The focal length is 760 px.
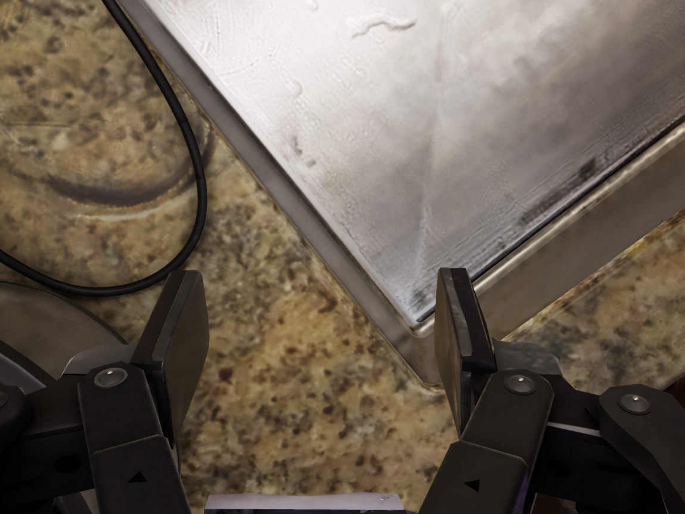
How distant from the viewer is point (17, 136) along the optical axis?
0.48 m

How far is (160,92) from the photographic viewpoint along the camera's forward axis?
472 mm

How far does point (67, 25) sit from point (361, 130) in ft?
0.81

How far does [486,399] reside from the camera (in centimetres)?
12.9

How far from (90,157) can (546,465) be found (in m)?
0.41

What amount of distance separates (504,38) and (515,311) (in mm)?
227

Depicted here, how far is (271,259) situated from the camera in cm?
49.1

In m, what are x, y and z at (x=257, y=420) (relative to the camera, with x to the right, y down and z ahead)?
(-0.057, 0.110, 0.510)

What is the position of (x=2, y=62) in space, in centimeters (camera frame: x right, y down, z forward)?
(-21.1, -12.0, 46.9)

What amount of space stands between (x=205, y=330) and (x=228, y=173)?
0.32 m

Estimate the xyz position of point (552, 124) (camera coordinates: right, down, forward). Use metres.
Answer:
(0.174, -0.110, 0.625)

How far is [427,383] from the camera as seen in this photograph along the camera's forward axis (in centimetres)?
53.9

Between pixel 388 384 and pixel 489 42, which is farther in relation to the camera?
pixel 489 42

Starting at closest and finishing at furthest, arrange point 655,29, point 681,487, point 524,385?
point 681,487 → point 524,385 → point 655,29

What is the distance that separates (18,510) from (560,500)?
58.2 cm

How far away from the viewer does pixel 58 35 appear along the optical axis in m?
0.47

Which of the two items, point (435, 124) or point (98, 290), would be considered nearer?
point (98, 290)

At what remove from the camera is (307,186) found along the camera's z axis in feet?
2.07

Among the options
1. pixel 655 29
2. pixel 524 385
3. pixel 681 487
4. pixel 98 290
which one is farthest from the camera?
pixel 655 29

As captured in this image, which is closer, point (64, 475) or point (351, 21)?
point (64, 475)

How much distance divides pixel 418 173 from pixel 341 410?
0.729 ft

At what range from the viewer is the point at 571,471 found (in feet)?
0.43

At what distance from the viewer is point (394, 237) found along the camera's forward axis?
25.16 inches
